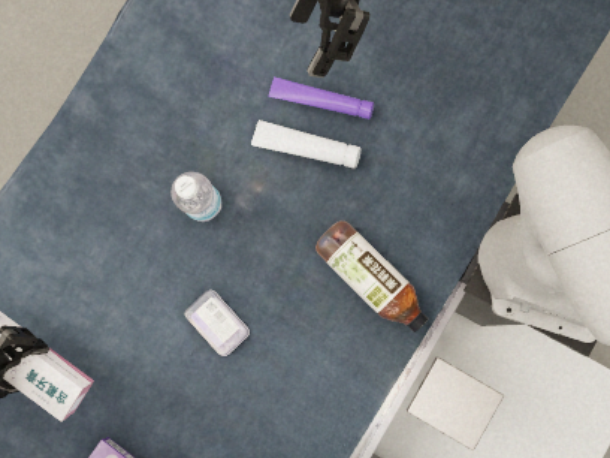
(1) Camera-to-clear plastic box at (229, 333) range?
[a] 0.67 meters [b] 1.23 meters
Solution: b
(2) Pick the farther one: point (404, 310) or point (510, 379).
[a] point (404, 310) [b] point (510, 379)
Solution: b
(3) does the camera sit more than 0.8 meters from the brown tea bottle at (349, 249)
[a] No [b] Yes
Solution: b
(4) Checking: how far is the clear water bottle at (202, 208) from my camera right now?
[a] 1.16 meters [b] 0.26 meters [c] 0.55 meters
Solution: a
